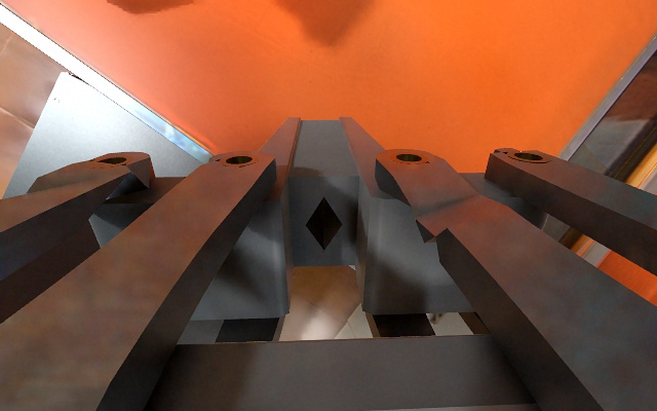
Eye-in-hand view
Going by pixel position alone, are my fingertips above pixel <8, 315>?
Yep
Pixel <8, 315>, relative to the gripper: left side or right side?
left
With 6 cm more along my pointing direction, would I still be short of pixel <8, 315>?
Yep
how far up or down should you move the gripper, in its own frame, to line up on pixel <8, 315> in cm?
down 18.9
